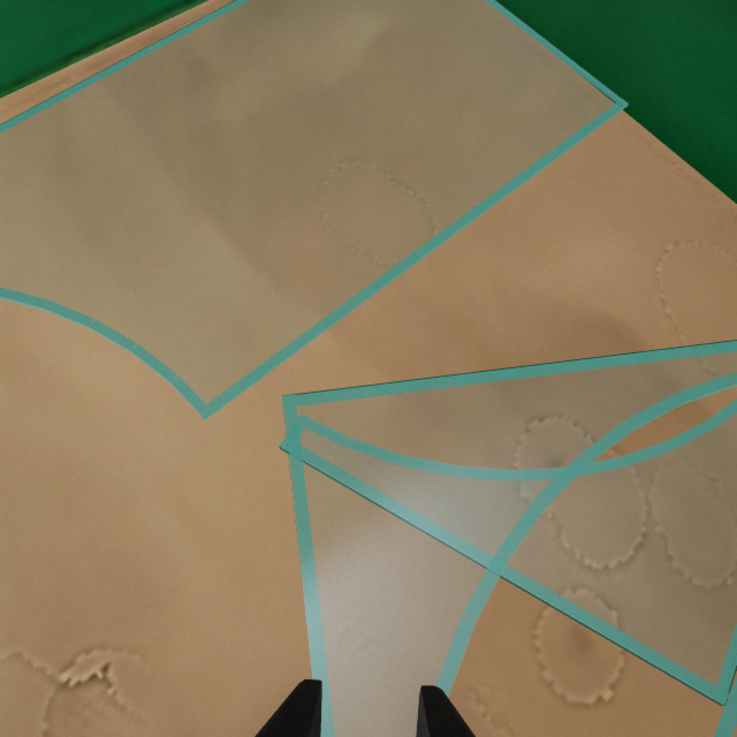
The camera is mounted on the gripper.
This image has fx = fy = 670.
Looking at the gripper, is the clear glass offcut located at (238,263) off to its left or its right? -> left
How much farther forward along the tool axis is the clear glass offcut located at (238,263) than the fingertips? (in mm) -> 75 millimetres
